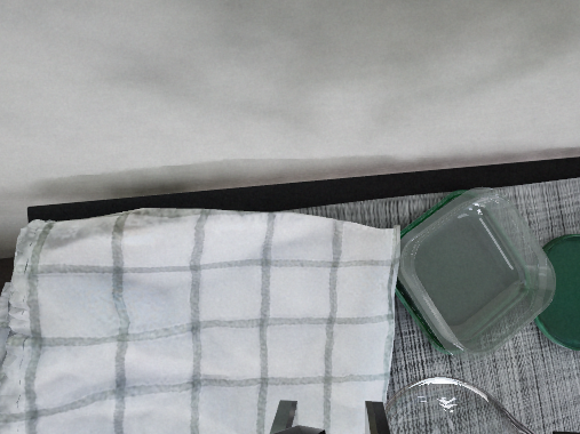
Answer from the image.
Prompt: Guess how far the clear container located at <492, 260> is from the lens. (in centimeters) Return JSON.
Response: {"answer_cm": 29.4}

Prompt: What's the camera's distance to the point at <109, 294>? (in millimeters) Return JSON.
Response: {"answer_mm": 240}

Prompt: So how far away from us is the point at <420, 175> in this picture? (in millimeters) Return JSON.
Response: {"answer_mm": 302}

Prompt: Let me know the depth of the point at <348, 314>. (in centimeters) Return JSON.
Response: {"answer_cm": 27.0}

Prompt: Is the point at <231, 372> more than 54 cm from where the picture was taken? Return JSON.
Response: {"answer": false}

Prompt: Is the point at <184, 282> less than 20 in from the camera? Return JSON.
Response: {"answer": true}

